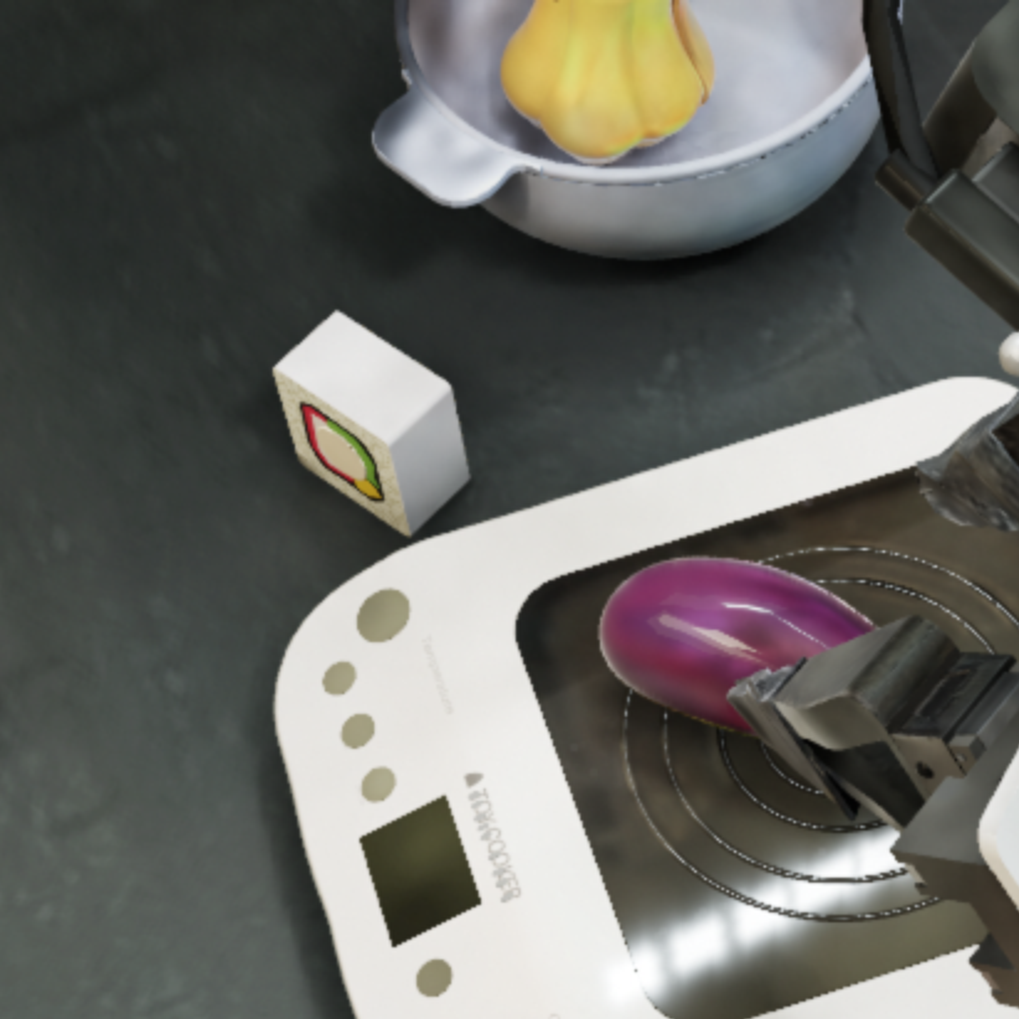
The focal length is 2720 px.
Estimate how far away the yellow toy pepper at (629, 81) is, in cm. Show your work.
Physical size ~ 5.0 cm
Opposite edges: (500, 81), (701, 81)
Size in pixels = 701 - 500 = 201 px
Depth = focal length * physical size / size in pixels = 2720 * 5.0 / 201 = 67.7 cm
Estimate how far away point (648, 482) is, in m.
0.600
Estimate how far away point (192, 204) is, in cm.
70.4
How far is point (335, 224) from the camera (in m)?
0.696
